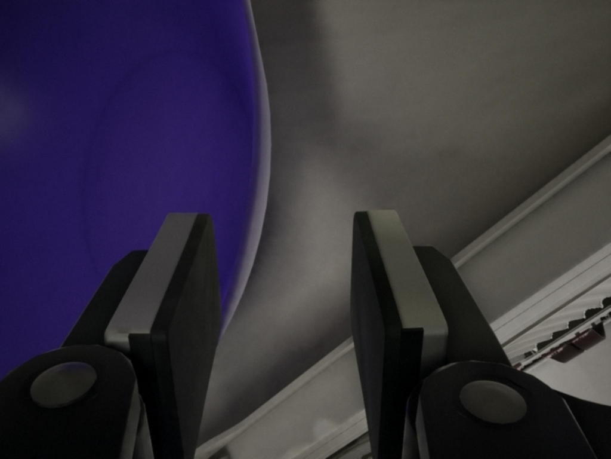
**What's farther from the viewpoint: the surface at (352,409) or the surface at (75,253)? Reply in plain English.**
The more distant is the surface at (75,253).

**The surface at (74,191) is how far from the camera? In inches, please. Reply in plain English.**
9.9 in.

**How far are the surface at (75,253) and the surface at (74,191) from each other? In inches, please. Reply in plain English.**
1.2 in

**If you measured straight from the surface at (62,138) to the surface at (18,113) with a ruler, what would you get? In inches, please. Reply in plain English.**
My estimate is 0.8 in.

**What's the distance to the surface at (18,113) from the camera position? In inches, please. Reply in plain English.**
Around 9.6 in.

